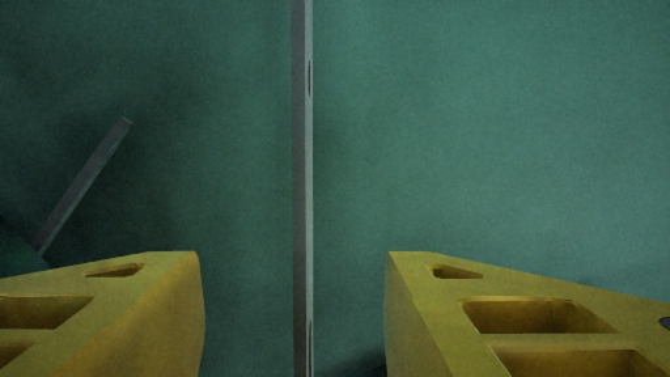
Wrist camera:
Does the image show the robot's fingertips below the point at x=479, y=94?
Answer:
Yes.
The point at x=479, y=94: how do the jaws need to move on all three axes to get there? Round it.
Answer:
0.03 m right / 0.01 m up / 0.04 m forward.
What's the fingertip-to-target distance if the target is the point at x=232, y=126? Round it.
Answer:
0.04 m.
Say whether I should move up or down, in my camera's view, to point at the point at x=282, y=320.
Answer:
Down.
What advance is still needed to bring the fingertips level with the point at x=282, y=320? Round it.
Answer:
0.03 m.
